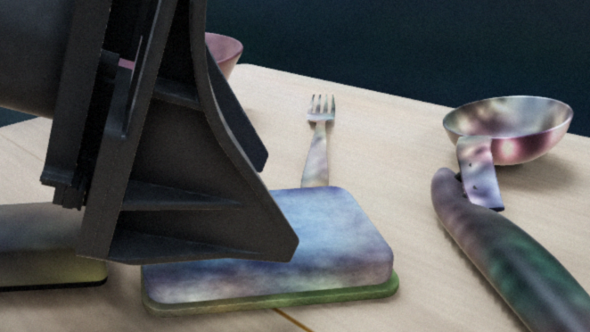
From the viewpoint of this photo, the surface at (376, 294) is 23.1 cm away.
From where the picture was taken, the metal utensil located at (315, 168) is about 34.2 cm away.
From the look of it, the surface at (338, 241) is 24.1 cm from the camera.
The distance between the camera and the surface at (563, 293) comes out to 20.6 cm.
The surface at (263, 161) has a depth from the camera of 27.9 cm.
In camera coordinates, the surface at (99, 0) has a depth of 15.6 cm.
